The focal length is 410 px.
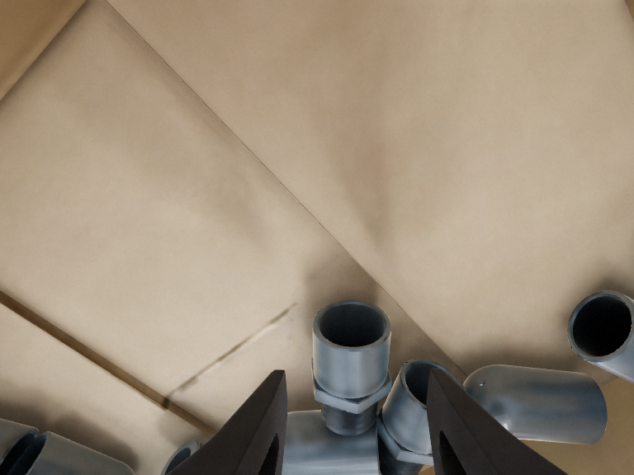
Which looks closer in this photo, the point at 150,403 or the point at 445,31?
the point at 445,31

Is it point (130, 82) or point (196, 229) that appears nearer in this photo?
point (130, 82)

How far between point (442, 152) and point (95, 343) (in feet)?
0.465

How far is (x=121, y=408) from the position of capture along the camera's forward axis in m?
0.171

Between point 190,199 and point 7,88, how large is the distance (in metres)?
0.052

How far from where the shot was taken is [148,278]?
145mm

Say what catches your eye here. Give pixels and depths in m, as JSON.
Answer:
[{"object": "gray adapter", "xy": [366, 335], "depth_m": 0.145}]

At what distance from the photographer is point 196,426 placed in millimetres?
175

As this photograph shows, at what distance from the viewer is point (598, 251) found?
12.9cm

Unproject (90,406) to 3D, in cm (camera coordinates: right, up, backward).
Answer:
(-8.9, -6.7, -17.0)

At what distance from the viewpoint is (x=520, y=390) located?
134 millimetres

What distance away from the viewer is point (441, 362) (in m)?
0.159

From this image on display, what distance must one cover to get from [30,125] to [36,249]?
0.042 meters

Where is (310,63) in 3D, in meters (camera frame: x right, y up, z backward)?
(-0.001, 0.046, -0.107)

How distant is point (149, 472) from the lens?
189 mm

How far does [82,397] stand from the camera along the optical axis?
0.168m

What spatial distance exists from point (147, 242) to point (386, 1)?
10.2cm
